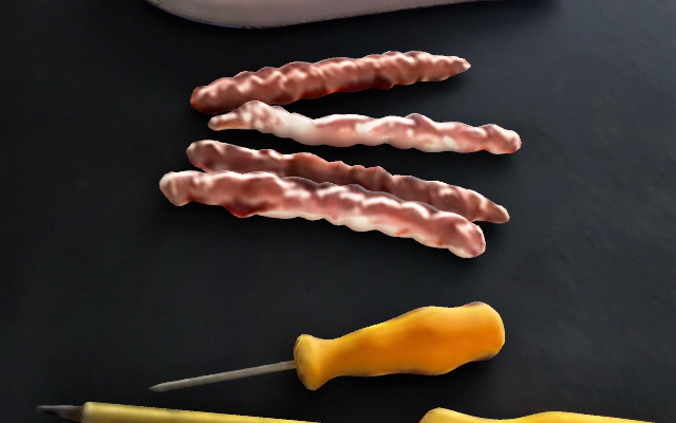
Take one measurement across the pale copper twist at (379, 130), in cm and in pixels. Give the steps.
True span ≈ 13.1 cm
Edge pixels: (214, 117), (520, 141)
Apparent span = √((520 − 214)² + (141 − 117)²) = 307 px
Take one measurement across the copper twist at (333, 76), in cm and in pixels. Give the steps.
True span ≈ 12.5 cm
Edge pixels: (191, 97), (462, 58)
Apparent span = √((462 − 191)² + (97 − 58)²) = 274 px
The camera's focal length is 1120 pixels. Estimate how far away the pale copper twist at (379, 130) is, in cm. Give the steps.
Distance from the camera = focal length × true span ÷ apparent span = 1120 × 13.1 ÷ 307 = 47.8 cm
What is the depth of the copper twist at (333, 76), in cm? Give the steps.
Distance from the camera = focal length × true span ÷ apparent span = 1120 × 12.5 ÷ 274 = 51.1 cm
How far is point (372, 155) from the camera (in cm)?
48.3
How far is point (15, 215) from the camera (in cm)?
44.9
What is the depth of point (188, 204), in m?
0.458
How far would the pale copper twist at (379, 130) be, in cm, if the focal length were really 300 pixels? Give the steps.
Distance from the camera = focal length × true span ÷ apparent span = 300 × 13.1 ÷ 307 = 12.8 cm
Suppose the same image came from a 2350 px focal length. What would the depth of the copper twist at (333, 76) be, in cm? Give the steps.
Distance from the camera = focal length × true span ÷ apparent span = 2350 × 12.5 ÷ 274 = 107.2 cm
